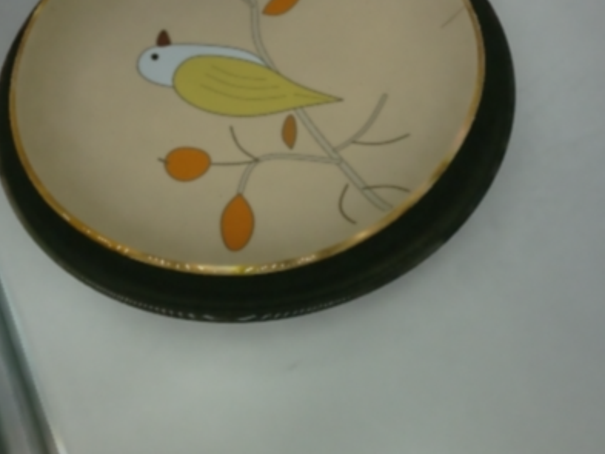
Prompt: From this vantage point, how far off is the cream bird plate near x=254, y=80, in centimeters? Digits only.
Response: 18.0

Prompt: Could you estimate how far pixel x=434, y=34 is from the camera, in centimeters? Digits only.
Response: 17.7

Prompt: How far off is pixel x=137, y=353 from whoever took this picture, in centimeters? Digits only.
Response: 15.5

Prompt: In three-dimensional space, how far apart are pixel x=270, y=288 and the cream bird plate near x=254, y=80, in centimeters? Digits only.
Response: 10.0

Prompt: Camera distance of pixel x=282, y=257, in centimeters? Digits only.
Response: 13.5

Prompt: How much further from the camera does pixel x=538, y=25 appear to be than pixel x=114, y=383, in centimeters? Digits only.
Response: 6.1

